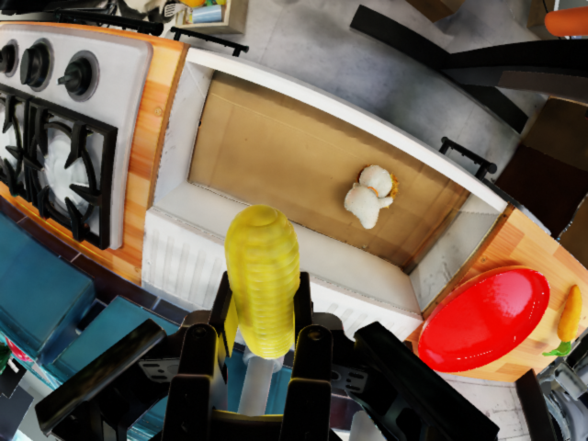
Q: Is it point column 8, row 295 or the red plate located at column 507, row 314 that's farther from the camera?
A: red plate located at column 507, row 314
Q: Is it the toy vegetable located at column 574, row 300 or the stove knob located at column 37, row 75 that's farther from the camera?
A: toy vegetable
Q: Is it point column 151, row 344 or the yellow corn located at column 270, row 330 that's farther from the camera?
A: yellow corn located at column 270, row 330
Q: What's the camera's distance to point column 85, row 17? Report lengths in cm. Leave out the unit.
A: 20.1
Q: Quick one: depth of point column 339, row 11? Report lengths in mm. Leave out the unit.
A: 569
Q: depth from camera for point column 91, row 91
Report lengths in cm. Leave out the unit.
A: 17.8
